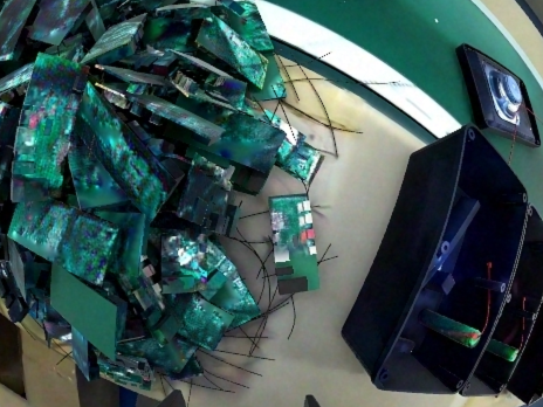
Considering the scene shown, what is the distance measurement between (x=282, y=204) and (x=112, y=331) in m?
0.150

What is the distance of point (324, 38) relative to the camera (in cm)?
24.2

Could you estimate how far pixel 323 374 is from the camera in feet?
0.750

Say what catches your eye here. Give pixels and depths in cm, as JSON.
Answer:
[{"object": "green circuit board", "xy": [299, 230], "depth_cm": 20.4}, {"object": "black base shell", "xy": [441, 289], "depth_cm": 21.2}, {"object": "black speaker housing", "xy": [488, 105], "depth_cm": 27.3}]

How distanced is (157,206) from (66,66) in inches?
3.70

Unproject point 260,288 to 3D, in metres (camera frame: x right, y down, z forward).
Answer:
(-0.010, 0.074, 0.220)

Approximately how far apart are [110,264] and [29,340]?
72.3cm

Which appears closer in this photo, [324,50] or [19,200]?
[19,200]

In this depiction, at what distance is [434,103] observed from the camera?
26.8cm

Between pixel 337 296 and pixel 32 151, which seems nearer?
pixel 32 151

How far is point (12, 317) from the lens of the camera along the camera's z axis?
12.0 cm

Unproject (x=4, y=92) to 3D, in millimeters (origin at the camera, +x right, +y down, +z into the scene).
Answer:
(-150, -67, 82)

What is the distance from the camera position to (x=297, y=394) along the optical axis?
0.222 metres

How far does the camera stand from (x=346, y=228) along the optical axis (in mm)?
238

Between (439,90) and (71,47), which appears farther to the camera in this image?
(439,90)

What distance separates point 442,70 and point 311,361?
405 mm

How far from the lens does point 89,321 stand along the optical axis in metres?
0.109

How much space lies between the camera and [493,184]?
222 millimetres
